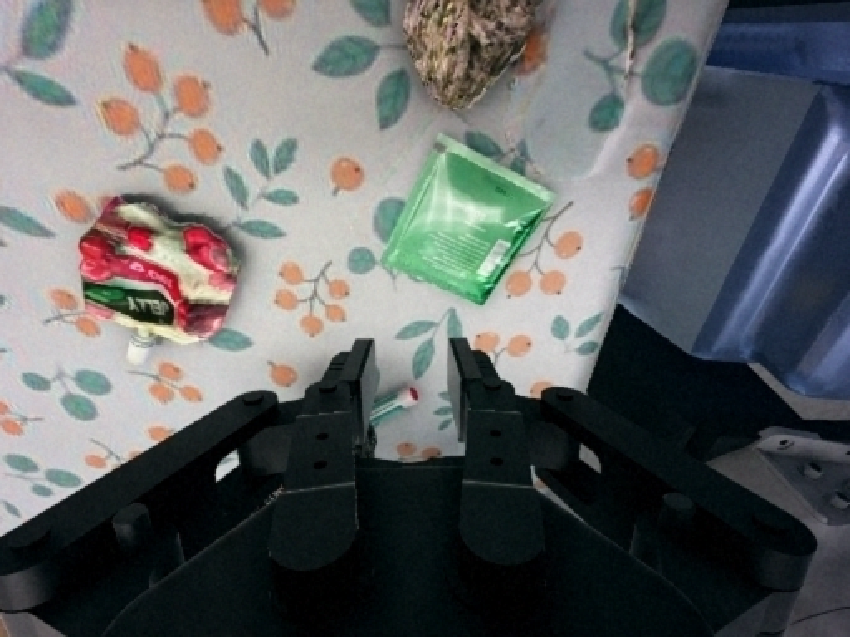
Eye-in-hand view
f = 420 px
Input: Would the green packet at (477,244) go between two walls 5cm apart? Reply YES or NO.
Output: NO
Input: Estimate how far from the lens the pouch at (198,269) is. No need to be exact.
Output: Along the camera's viewing axis, the pouch at (198,269) is 28cm out.
